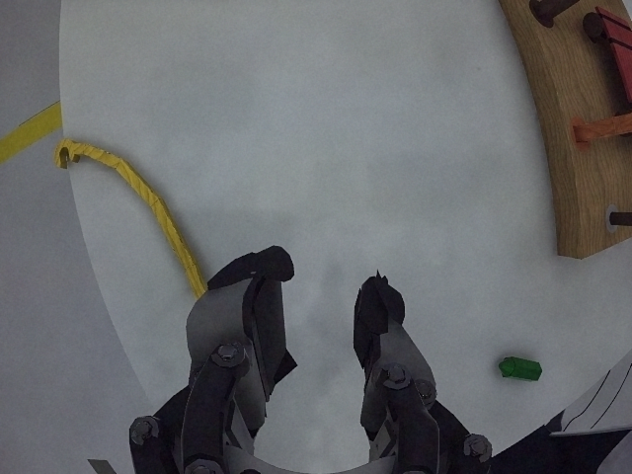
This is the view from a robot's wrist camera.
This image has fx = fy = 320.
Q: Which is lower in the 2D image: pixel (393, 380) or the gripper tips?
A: pixel (393, 380)
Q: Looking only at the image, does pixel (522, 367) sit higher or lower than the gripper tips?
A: lower
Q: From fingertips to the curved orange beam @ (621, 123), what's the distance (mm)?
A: approx. 217 mm
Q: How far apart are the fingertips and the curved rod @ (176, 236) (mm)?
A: approx. 95 mm
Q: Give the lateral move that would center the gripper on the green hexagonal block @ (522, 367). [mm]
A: right 155 mm
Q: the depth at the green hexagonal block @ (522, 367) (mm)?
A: approx. 191 mm
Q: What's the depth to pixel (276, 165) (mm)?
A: approx. 181 mm
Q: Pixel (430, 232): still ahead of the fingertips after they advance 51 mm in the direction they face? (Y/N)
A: Y
